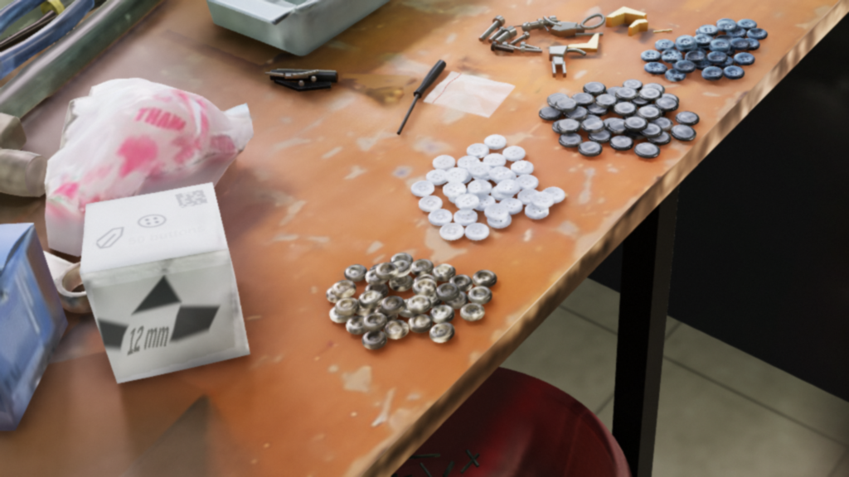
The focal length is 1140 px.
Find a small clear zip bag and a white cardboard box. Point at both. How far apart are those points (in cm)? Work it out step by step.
Small clear zip bag: pixel (491, 93), depth ≈ 77.7 cm
White cardboard box: pixel (163, 249), depth ≈ 56.1 cm
Gap across the image ≈ 20.3 cm
Depth gap = 77.7 - 56.1 = 21.6 cm
Distance = √(gap across the image² + depth gap²) = √(20.3² + 21.6²) = 29.6 cm
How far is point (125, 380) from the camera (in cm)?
59.6
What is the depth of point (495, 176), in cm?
70.2
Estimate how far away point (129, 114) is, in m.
0.660
